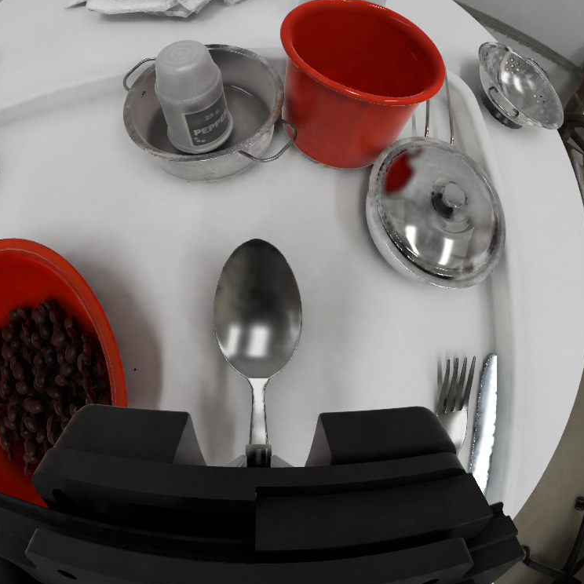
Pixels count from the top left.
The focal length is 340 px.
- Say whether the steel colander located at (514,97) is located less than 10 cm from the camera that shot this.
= No.
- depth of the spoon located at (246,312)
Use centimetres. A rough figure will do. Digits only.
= 15
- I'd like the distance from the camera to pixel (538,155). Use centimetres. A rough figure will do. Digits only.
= 25
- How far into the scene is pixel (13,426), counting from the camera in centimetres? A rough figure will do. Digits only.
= 15
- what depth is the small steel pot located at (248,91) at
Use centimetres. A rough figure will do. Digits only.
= 21
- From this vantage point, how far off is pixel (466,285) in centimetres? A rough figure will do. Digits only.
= 18
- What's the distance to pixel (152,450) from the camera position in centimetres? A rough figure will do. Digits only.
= 4
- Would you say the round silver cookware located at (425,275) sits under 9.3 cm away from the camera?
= No.
